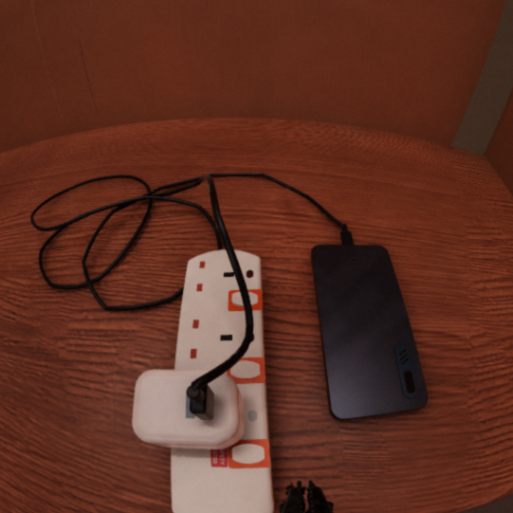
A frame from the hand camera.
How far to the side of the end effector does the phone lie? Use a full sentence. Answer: The lateral move that lines the hand up with the phone is 55 millimeters to the right.
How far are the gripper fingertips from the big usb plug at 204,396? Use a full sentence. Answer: The big usb plug at 204,396 is located 60 millimeters from the end effector's fingertips.
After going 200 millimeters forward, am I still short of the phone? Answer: no
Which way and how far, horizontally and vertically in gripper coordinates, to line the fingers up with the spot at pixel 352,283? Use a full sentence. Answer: The alignment correction needed for the spot at pixel 352,283 in the gripper frame is 46 millimeters to the right and 30 millimeters up.
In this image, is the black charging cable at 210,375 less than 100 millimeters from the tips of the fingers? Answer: yes
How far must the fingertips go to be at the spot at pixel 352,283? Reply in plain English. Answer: Distance from the fingertips to the spot at pixel 352,283: 184 millimeters.
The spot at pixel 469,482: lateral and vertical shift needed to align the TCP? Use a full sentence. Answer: Aiming the tool tip at the spot at pixel 469,482 without moving forward requires 130 millimeters to the right and 88 millimeters down.
